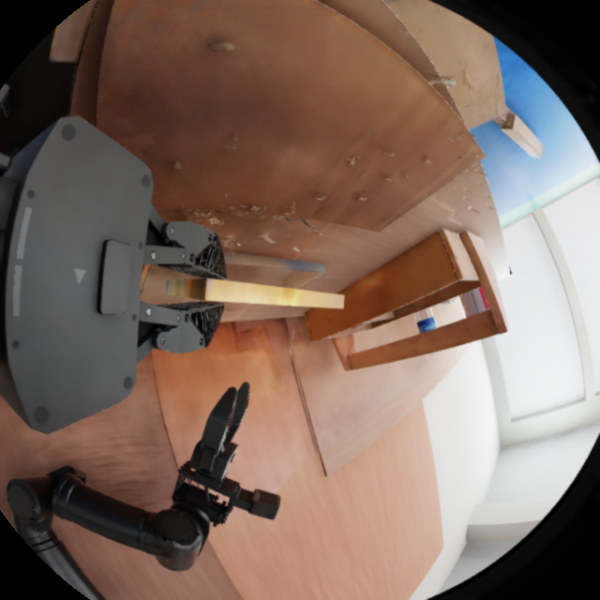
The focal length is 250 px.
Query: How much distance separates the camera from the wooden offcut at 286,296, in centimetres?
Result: 21.8
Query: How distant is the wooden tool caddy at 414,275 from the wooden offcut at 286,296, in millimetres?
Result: 306
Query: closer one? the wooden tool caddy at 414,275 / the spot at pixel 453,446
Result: wooden tool caddy at 414,275
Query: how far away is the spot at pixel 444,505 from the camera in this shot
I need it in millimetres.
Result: 1073
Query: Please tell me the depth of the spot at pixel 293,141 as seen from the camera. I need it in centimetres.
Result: 13.8
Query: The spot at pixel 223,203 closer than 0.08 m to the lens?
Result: no
